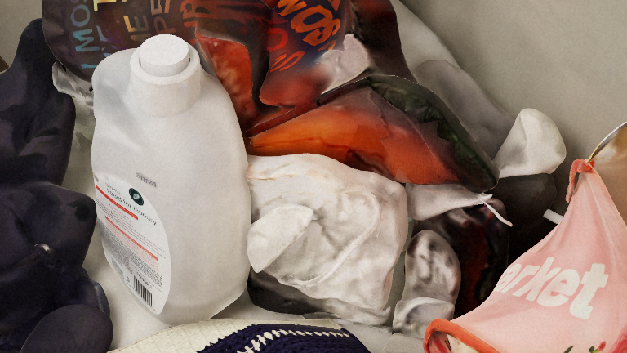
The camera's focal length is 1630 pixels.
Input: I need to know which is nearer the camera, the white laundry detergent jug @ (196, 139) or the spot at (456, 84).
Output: Between the white laundry detergent jug @ (196, 139) and the spot at (456, 84), the one closer to the camera is the white laundry detergent jug @ (196, 139).
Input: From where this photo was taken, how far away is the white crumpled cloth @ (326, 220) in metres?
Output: The z-distance from the camera to the white crumpled cloth @ (326, 220) is 1.45 metres.
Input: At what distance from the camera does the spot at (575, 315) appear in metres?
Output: The distance between the lens and the spot at (575, 315) is 1.22 metres.
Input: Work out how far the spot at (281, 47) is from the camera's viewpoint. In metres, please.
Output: The depth of the spot at (281, 47) is 1.49 metres.
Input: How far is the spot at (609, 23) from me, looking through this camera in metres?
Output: From where the picture was taken, the spot at (609, 23) is about 1.43 metres away.
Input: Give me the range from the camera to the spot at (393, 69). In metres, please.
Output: The spot at (393, 69) appears at a camera distance of 1.42 metres.
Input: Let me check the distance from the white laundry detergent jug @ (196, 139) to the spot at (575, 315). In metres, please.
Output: The spot at (575, 315) lies at a distance from the white laundry detergent jug @ (196, 139) of about 0.36 metres.
